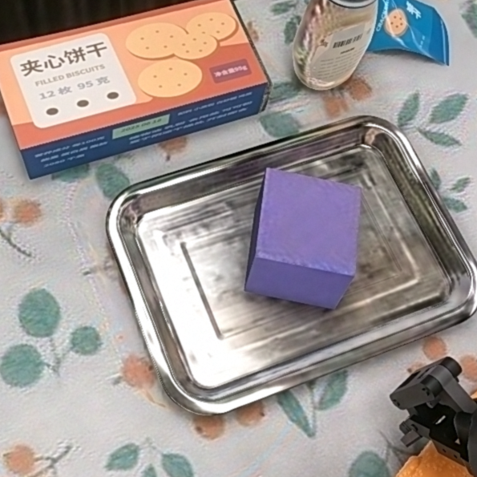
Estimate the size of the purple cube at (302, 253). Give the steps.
True span ≈ 9.5 cm
Opposite edges: (293, 301), (317, 178)
Apparent span = √((317 − 293)² + (301 − 178)²) = 125 px
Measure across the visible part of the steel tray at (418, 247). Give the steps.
True span ≈ 25.4 cm
Opposite edges: (135, 314), (443, 202)
Apparent span = √((443 − 135)² + (314 − 202)²) = 328 px
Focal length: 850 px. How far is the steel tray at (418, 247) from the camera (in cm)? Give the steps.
Distance from the camera = focal length × true span / apparent span = 850 × 25.4 / 328 = 65.8 cm
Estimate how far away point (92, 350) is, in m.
0.606
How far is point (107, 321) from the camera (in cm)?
61.6
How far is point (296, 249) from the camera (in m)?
0.575
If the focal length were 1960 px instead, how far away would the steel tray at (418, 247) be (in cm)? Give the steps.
Distance from the camera = focal length × true span / apparent span = 1960 × 25.4 / 328 = 151.8 cm
